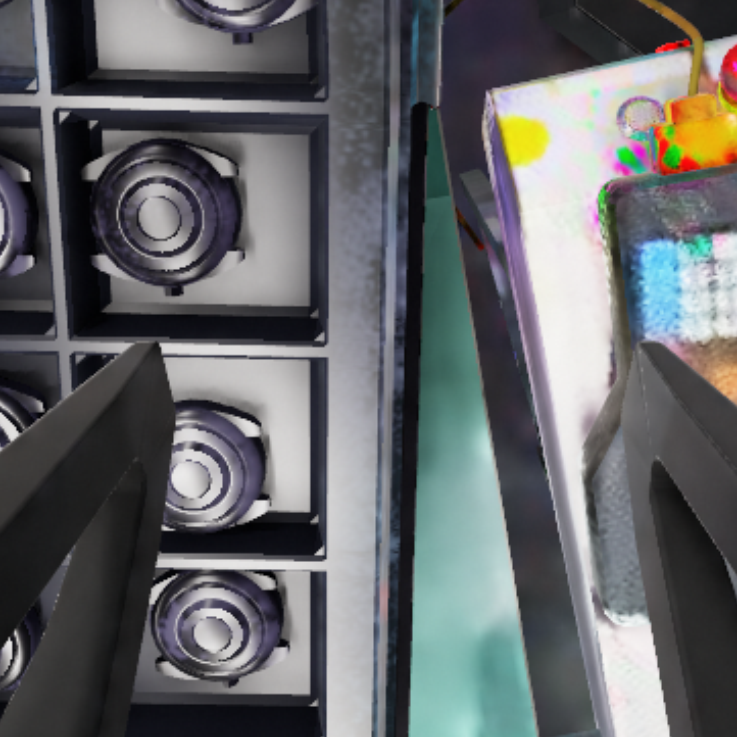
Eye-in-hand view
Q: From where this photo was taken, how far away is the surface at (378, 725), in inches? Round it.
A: 11in
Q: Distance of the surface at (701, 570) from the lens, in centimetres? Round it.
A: 10cm
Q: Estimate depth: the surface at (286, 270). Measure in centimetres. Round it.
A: 26cm
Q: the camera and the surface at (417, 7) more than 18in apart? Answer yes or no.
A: no
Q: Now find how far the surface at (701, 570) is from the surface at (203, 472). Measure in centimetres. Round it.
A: 18cm
